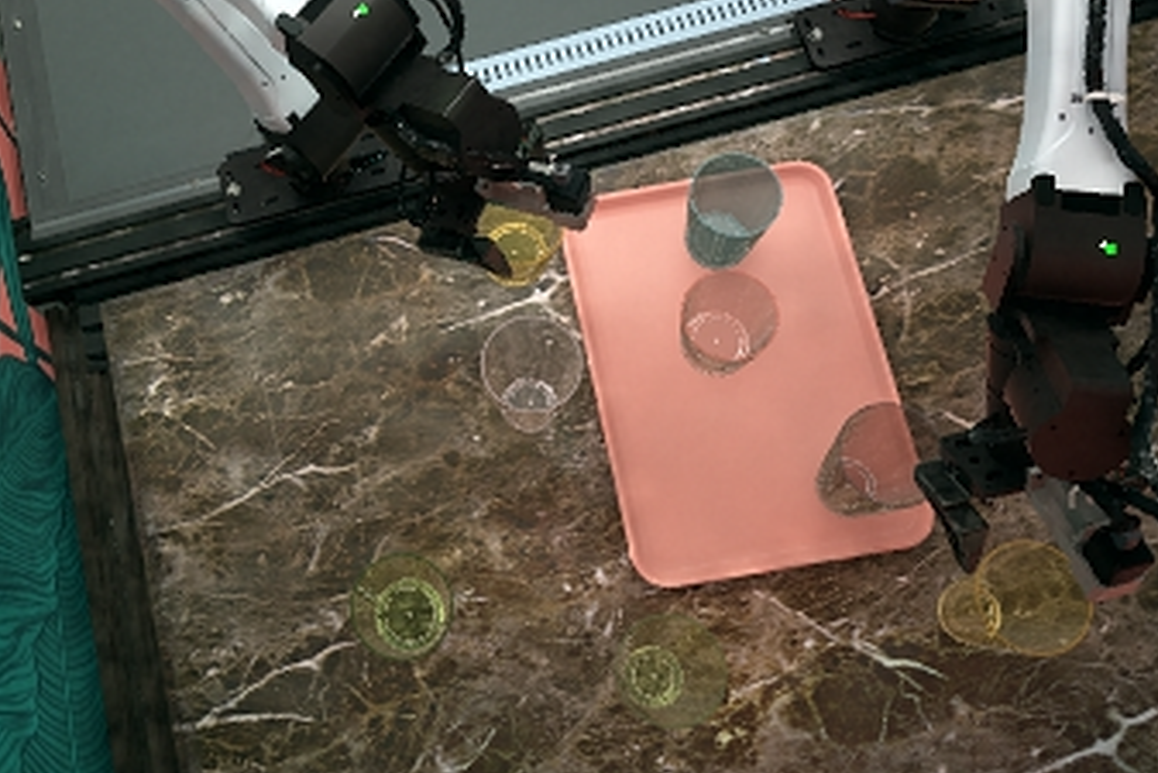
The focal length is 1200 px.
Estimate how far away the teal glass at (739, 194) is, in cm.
110.7
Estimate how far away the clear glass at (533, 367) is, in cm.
103.0
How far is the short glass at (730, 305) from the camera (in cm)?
106.3
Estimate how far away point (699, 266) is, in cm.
115.5
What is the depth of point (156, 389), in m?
1.156
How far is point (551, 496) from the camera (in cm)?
109.2
